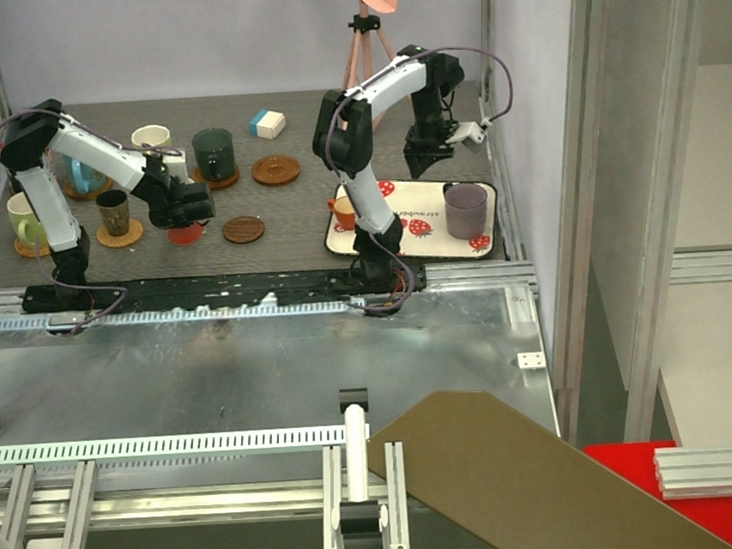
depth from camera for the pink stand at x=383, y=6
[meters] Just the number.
2.57

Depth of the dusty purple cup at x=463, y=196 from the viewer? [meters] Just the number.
2.67

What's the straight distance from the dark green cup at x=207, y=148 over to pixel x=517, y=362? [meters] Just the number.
0.93

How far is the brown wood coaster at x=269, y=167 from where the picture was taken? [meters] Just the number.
2.88

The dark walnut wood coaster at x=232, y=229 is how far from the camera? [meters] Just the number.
2.71

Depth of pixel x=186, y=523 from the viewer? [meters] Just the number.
2.14

